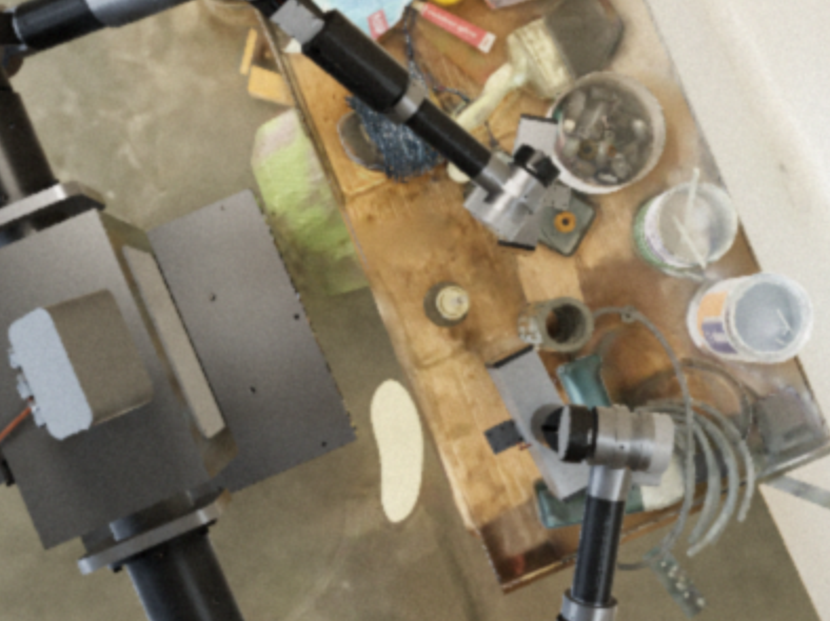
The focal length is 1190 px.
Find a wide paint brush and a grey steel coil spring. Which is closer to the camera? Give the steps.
Wide paint brush: at (580, 34), depth ≈ 155.7 cm
Grey steel coil spring: at (580, 325), depth ≈ 141.1 cm
Comparison: 141.1 < 155.7
Answer: grey steel coil spring
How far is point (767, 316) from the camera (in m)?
1.516
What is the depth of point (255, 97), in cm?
255.3
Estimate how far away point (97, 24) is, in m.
1.243
